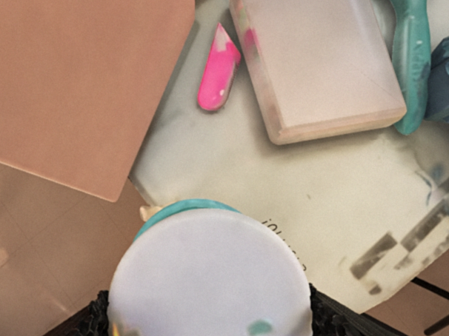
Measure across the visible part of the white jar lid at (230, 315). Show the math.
True size ≈ 6.5 cm
Edge pixels: (108, 320), (311, 312)
Size in the image = √((311 − 108)² + (320 − 312)²) = 203 px
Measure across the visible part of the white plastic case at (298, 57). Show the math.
True size ≈ 9.2 cm
Edge pixels: (249, 73), (381, 32)
Size in the image = √((381 − 249)² + (73 − 32)²) = 138 px
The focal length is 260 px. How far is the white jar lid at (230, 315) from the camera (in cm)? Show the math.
Depth = focal length × true size / size in the image = 260 × 6.5 / 203 = 8.3 cm
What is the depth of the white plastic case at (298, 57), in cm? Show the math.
Depth = focal length × true size / size in the image = 260 × 9.2 / 138 = 17.3 cm
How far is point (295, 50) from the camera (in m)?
0.17
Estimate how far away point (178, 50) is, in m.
0.19
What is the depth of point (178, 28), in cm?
17.5
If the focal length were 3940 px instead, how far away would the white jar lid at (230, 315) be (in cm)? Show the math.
Depth = focal length × true size / size in the image = 3940 × 6.5 / 203 = 126.2 cm
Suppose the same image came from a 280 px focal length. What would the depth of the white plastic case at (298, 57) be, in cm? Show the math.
Depth = focal length × true size / size in the image = 280 × 9.2 / 138 = 18.7 cm
